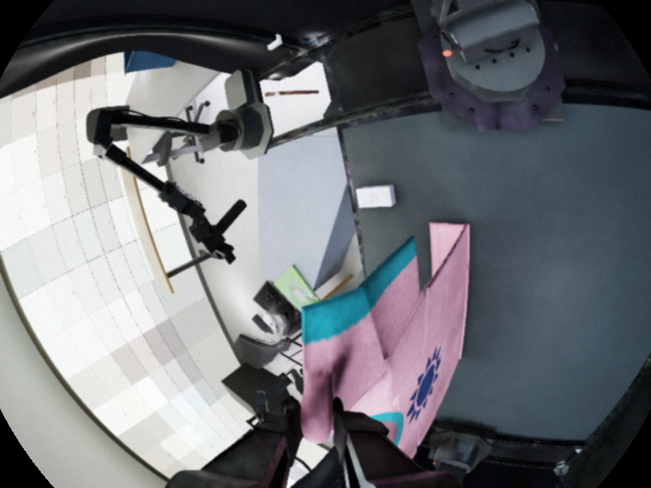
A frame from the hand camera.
[INFO] the white box at (375, 195) left or right of hand: Right.
[INFO] TCP to the white box at (375, 195) along tool axis: 13.3 inches.
[INFO] wrist image vertical delta from the gripper axis to the white box at (375, 195): Up: 7.0 inches.
